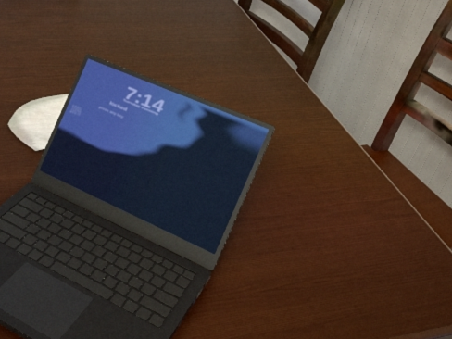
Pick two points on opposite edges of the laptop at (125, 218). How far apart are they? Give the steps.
Real size ~ 32.1 cm
Endpoints: (37, 165), (212, 270)
Size in pixels = sqrt((212 - 37)**2 + (270 - 165)**2) = 204 px
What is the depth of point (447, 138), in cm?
149.0
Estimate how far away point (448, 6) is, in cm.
145.4
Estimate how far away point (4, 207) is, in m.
0.849
